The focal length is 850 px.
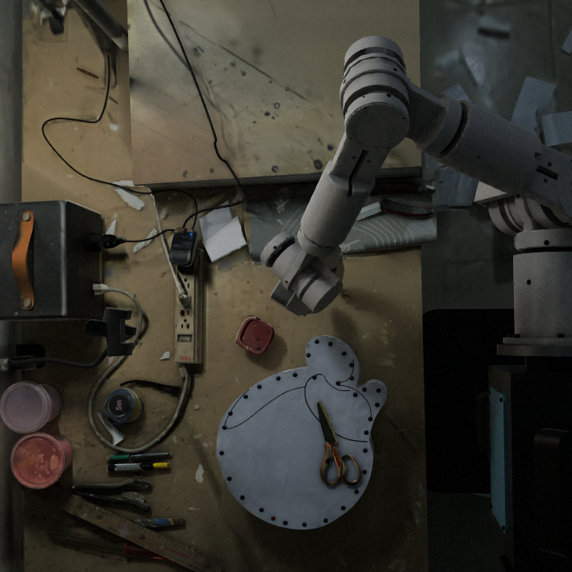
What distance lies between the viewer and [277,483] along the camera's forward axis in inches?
68.83

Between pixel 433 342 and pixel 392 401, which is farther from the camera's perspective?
pixel 433 342

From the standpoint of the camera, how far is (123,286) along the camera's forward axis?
1.912m

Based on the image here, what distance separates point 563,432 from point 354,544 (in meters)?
0.869

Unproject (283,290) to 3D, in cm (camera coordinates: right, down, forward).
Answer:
(-0.5, 0.7, 153.1)

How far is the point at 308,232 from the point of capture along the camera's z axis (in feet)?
4.105

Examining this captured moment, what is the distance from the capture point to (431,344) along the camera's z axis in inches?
95.60

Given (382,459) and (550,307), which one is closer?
(550,307)

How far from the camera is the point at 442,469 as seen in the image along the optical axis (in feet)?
7.899

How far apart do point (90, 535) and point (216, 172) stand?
854 mm

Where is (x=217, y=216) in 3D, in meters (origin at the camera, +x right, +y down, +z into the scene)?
(-0.153, -0.155, 1.884)

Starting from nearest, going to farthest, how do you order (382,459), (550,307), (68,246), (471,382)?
(550,307), (68,246), (382,459), (471,382)

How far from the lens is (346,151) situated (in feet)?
3.762

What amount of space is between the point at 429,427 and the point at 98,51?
1347mm

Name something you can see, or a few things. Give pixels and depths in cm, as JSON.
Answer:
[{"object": "pale lobed disc", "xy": [280, 480], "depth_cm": 174.8}, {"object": "black charger plug", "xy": [180, 248], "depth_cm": 182.9}, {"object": "lilac tub", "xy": [22, 398], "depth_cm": 182.5}, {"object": "pink tub", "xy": [30, 456], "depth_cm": 181.8}]

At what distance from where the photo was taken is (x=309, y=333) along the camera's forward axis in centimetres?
185.5

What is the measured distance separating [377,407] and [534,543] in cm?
55.2

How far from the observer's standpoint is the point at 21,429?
1.821m
